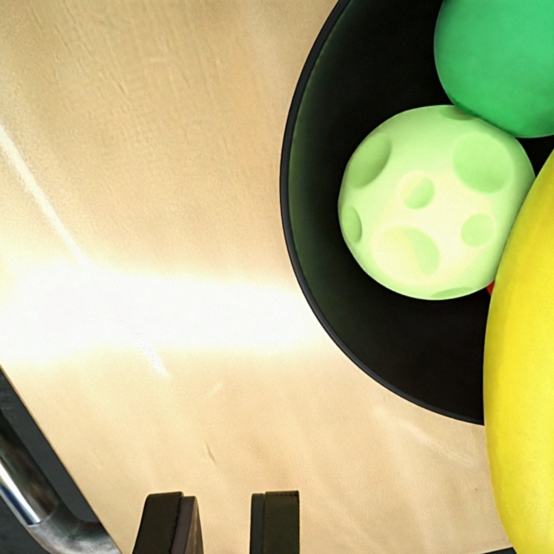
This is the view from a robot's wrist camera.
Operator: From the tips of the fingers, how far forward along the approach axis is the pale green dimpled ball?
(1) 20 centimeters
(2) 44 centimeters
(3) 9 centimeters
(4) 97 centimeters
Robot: (3) 9 centimeters
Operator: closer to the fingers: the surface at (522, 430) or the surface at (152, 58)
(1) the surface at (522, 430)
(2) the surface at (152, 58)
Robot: (1) the surface at (522, 430)
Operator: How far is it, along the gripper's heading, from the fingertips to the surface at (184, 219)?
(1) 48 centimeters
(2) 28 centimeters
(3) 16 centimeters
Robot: (3) 16 centimeters
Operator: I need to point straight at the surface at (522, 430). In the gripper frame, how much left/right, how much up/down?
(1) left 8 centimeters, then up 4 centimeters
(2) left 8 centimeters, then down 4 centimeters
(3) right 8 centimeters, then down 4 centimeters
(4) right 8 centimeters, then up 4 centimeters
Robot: (3) right 8 centimeters, then down 4 centimeters
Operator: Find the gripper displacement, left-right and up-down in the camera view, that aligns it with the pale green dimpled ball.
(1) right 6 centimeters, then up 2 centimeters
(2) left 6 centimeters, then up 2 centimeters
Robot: (1) right 6 centimeters, then up 2 centimeters
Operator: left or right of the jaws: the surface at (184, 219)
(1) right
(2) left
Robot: (2) left
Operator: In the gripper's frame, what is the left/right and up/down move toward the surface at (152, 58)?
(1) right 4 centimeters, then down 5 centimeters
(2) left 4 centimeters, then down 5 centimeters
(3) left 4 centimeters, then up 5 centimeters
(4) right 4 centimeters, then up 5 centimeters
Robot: (3) left 4 centimeters, then up 5 centimeters
